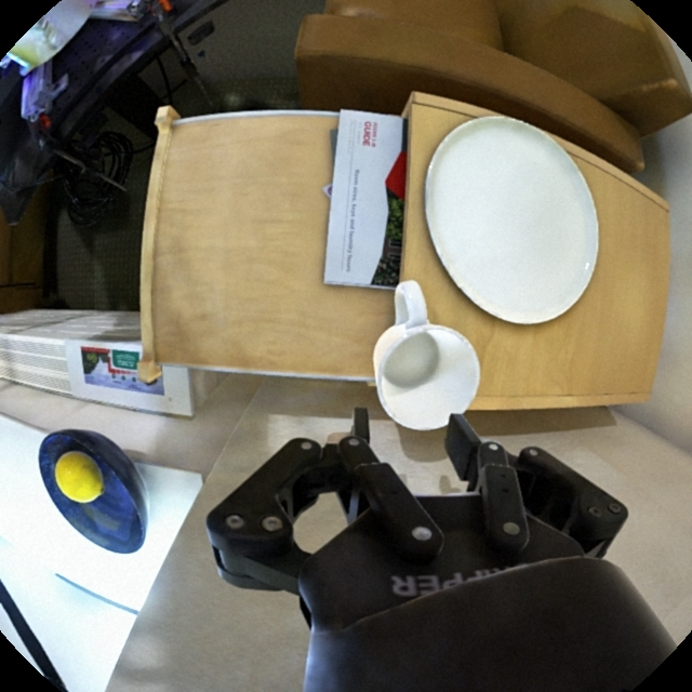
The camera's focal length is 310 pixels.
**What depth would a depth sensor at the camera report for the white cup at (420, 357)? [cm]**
34.3 centimetres

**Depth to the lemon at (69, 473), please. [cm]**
24.8 centimetres

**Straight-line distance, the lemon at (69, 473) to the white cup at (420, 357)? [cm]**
45.6 centimetres

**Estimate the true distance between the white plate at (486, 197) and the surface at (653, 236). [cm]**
38.1 centimetres

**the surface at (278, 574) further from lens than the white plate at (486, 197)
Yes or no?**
no

